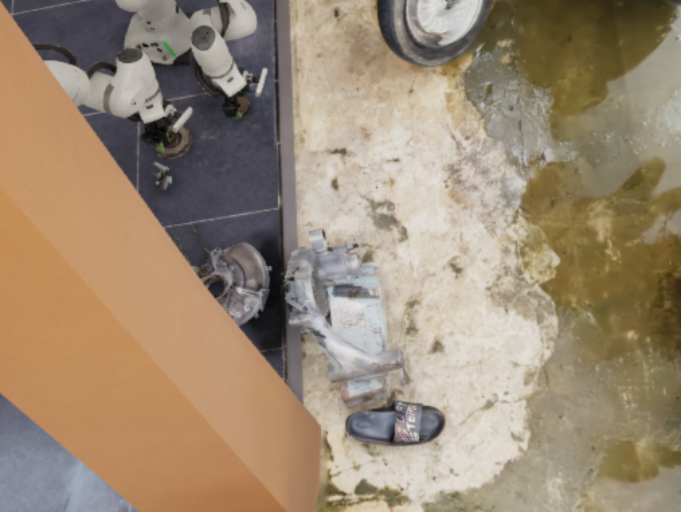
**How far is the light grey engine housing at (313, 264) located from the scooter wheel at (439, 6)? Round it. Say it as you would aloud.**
Eighty-four centimetres.

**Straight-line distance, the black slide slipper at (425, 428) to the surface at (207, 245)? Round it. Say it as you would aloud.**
Seventy-nine centimetres.

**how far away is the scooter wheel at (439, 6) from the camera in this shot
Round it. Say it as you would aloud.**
Four hundred twenty-one centimetres.

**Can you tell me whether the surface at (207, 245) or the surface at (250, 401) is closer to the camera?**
The surface at (250, 401).

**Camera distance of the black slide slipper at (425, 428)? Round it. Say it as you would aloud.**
Three hundred eighty-six centimetres.

